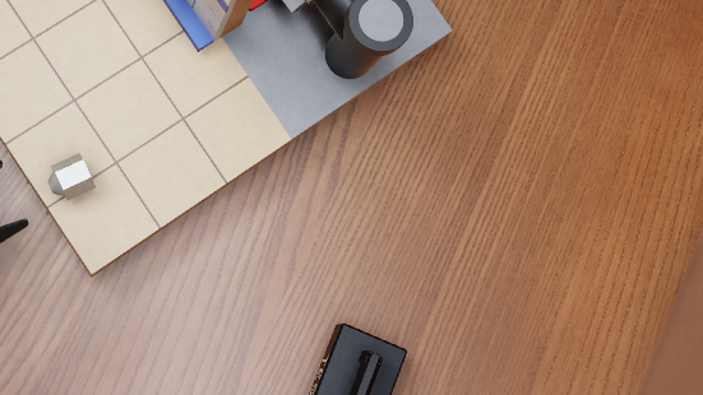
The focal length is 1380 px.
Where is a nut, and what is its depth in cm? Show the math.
Location: (74, 172)
Opposite edges: (50, 187), (89, 169)
Apparent span = sqrt((89 - 50)^2 + (187 - 169)^2) = 43 px
Actual span ≈ 2.7 cm
Distance from the camera = focal length * actual span / apparent span = 1380 * 2.7 / 43 = 86.7 cm
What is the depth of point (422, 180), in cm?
97.4
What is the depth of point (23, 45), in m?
0.919
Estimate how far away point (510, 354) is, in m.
0.956
